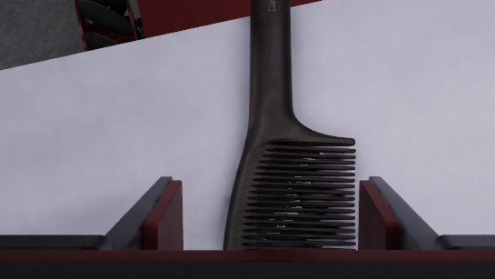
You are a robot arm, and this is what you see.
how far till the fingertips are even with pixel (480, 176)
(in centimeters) 8.0 cm from the fingertips.
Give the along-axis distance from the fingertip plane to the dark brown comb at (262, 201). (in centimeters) About 6.2 cm along the axis.
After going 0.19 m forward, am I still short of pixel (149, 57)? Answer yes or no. No
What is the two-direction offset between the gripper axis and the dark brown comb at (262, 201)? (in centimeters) Move the gripper 0.3 cm to the left and 1.2 cm down.
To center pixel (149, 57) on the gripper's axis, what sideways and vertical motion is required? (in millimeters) To center pixel (149, 57) on the tool axis, the gripper moves 56 mm to the left and 41 mm up.
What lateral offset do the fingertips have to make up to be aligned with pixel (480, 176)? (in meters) My estimate is 0.088 m to the right.
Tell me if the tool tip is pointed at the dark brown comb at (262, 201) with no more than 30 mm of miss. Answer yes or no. Yes
